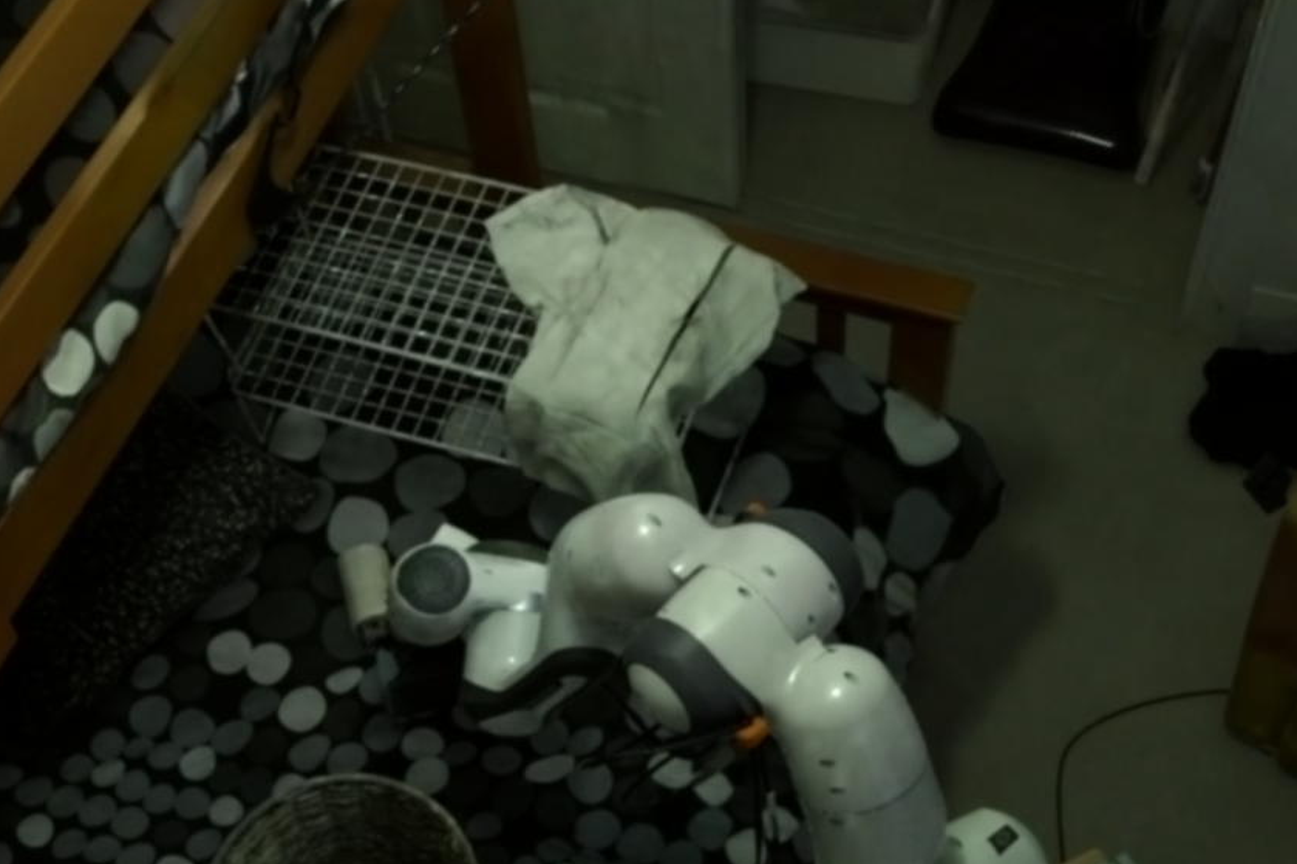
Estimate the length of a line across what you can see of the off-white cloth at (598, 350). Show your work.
Physical span ≈ 34.5 cm
Endpoints: (536, 479), (667, 208)
Span in pixels = √((667 - 536)² + (479 - 208)²) = 301 px
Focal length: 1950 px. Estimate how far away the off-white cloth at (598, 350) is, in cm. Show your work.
Distance from the camera = focal length · physical span / span in pixels = 1950 · 34.5 / 301 = 223.5 cm
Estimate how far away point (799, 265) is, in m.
2.41
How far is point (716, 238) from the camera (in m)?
2.15
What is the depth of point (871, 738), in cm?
150.0
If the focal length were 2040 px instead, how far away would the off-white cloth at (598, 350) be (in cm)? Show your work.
Distance from the camera = focal length · physical span / span in pixels = 2040 · 34.5 / 301 = 233.8 cm
